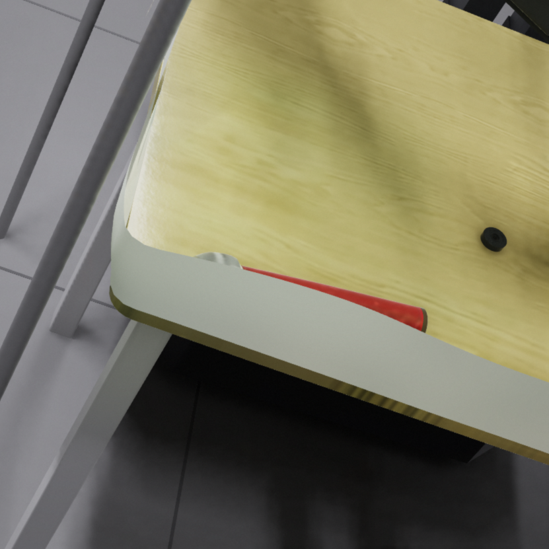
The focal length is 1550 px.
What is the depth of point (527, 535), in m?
2.377
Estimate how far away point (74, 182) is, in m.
2.504
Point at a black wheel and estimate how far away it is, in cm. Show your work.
Location: (496, 242)
Opposite edges: (484, 229), (503, 249)
Apparent size = √((503 − 484)² + (249 − 229)²) = 28 px
Real size ≈ 2.8 cm
Depth = focal length × real size ÷ apparent size = 1550 × 2.8 ÷ 28 = 155.0 cm
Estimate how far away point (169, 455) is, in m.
2.233
